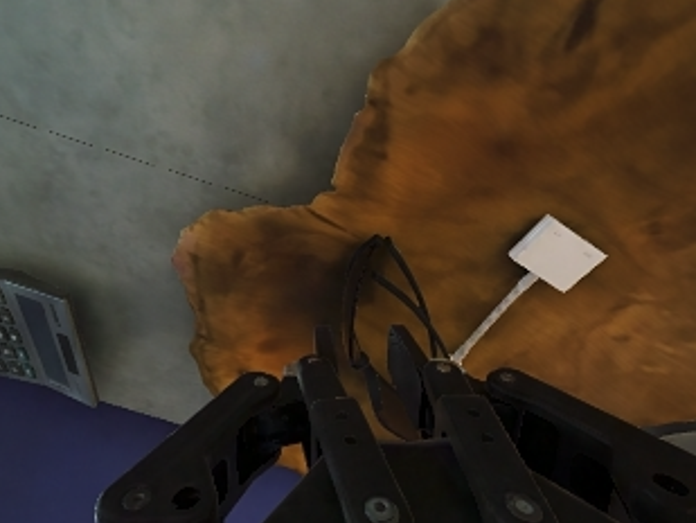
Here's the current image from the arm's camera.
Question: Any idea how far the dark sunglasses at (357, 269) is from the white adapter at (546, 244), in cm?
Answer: 9.4 centimetres

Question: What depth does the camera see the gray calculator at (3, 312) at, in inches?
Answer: 9.4 inches

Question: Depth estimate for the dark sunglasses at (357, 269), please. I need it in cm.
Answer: 18.8 centimetres

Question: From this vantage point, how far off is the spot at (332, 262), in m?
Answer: 0.203 metres

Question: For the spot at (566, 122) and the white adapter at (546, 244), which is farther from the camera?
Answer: the white adapter at (546, 244)

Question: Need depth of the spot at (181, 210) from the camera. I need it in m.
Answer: 0.221 metres

